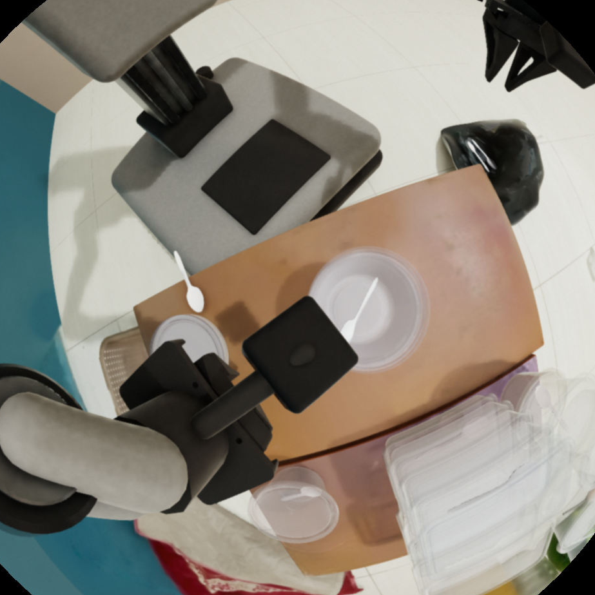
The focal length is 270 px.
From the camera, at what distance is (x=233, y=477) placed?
0.431 feet

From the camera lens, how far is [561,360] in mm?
527

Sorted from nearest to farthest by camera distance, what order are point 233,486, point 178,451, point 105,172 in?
point 178,451
point 233,486
point 105,172

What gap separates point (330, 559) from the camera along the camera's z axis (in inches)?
12.50

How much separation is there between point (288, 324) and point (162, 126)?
487 millimetres

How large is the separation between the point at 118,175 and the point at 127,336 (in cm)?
37.7

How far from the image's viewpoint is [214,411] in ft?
0.362

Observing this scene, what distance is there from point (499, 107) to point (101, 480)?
1.171 metres

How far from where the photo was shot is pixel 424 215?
32.6 centimetres

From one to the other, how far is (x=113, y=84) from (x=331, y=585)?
2.154 m

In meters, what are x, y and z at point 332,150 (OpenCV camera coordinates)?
(0.065, -0.266, 0.429)

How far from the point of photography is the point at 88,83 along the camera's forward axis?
2.534 feet

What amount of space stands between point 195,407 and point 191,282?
0.868 ft

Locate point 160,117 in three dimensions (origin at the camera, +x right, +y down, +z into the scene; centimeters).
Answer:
(-23.6, -32.0, 34.8)

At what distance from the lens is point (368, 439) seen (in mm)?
325

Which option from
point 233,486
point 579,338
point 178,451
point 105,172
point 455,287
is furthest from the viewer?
point 105,172

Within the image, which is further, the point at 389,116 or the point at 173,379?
the point at 389,116

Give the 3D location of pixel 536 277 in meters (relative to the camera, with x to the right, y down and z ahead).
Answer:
(0.694, -0.062, 0.550)

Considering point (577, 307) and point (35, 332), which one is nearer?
point (577, 307)

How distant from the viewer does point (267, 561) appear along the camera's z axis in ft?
1.697

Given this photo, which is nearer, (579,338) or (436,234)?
(436,234)

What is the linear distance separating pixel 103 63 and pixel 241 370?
401mm

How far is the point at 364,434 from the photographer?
12.82 inches
